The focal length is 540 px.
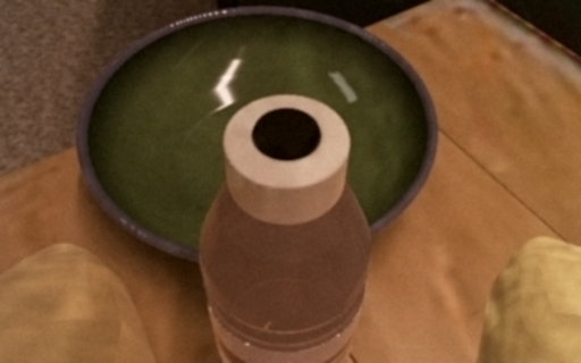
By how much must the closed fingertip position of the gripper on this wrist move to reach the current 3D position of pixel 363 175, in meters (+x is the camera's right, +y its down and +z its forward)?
(0.043, -0.030, 0.195)

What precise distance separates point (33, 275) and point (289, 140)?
7.2cm

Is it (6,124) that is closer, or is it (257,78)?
(257,78)

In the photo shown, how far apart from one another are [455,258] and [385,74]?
12.8 centimetres

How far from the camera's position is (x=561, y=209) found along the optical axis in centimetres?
34.0

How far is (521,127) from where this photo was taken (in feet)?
1.260

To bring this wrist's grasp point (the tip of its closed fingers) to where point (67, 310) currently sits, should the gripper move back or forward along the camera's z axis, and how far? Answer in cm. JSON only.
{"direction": "back", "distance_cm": 7.8}

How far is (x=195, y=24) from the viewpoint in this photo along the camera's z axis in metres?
0.376

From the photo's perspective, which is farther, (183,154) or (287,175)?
(183,154)

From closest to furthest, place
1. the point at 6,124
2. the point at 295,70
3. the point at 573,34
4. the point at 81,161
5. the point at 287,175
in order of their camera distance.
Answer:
1. the point at 287,175
2. the point at 81,161
3. the point at 295,70
4. the point at 573,34
5. the point at 6,124

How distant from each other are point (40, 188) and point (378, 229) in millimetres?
217

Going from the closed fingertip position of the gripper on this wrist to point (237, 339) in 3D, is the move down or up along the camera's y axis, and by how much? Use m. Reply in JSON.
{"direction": "down", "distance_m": 0.027}

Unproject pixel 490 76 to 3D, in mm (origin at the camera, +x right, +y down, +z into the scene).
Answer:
(154, -81, 418)

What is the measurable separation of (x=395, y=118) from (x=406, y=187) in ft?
0.228

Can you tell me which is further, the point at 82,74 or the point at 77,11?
the point at 77,11

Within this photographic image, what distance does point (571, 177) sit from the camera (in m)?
0.356

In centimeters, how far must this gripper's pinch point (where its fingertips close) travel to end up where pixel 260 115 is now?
4.5

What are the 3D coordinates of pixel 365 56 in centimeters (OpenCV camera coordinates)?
(5.1, -8.5, 36.9)

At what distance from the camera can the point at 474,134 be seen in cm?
37.9

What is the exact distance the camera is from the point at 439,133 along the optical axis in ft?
1.245

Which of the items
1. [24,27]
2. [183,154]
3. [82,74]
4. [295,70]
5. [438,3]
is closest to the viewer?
[183,154]

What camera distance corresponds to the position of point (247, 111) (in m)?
0.146

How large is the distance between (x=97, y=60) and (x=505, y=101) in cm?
93.1

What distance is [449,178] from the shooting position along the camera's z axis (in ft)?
1.162

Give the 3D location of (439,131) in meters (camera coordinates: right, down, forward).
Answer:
(0.105, -0.035, 0.381)

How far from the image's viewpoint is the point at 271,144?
13.4 centimetres

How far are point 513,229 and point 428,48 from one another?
0.177 meters
